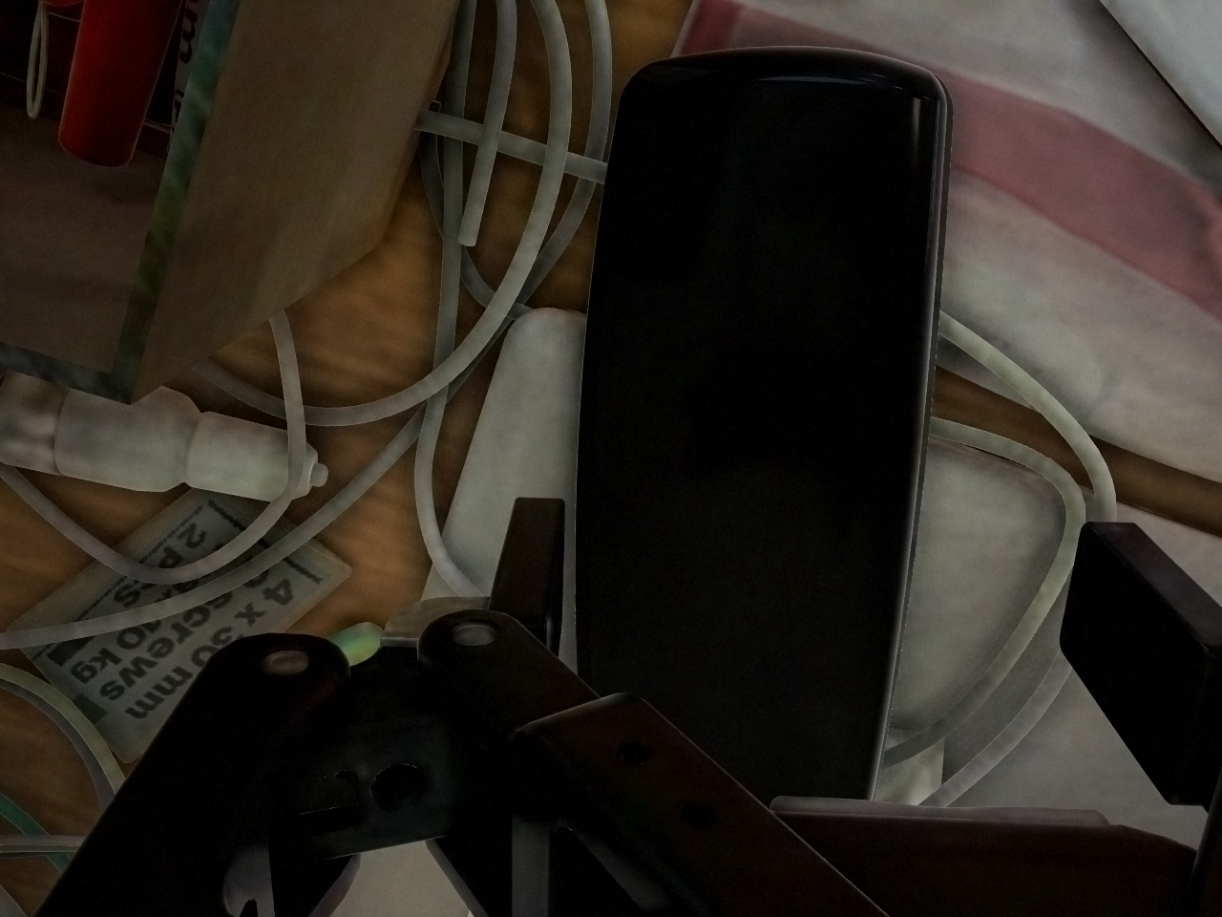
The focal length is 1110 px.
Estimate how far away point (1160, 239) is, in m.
0.204
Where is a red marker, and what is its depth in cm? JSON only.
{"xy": [87, 130], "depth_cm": 16.4}
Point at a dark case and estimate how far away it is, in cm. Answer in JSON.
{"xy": [695, 474], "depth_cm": 19.5}
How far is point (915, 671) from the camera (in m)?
0.238
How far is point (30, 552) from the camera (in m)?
0.248
